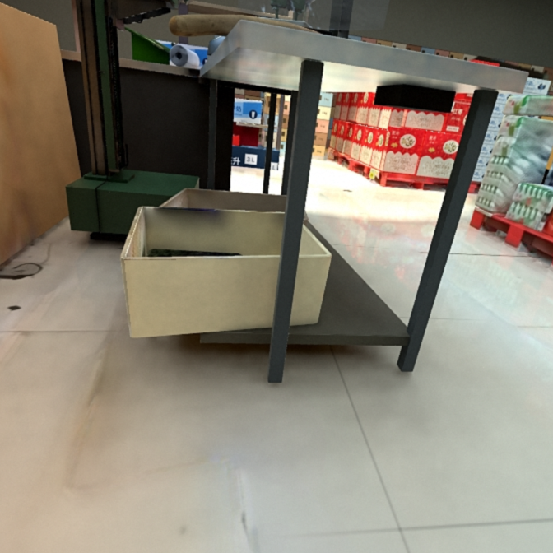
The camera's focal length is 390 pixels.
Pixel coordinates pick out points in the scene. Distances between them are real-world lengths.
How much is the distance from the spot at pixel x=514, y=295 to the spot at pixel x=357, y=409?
They're about 121 centimetres apart.
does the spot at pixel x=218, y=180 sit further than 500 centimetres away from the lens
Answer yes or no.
No.
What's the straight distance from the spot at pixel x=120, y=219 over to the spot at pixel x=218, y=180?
Looks like 95 centimetres.
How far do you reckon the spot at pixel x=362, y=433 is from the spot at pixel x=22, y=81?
Roughly 190 centimetres in a straight line.
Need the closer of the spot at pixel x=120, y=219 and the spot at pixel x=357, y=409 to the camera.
I'd say the spot at pixel x=357, y=409.
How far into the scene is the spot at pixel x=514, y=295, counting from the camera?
Maybe 176 centimetres.
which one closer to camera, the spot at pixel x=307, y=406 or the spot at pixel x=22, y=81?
The spot at pixel x=307, y=406 sits closer.
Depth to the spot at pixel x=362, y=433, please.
It's 91 centimetres away.
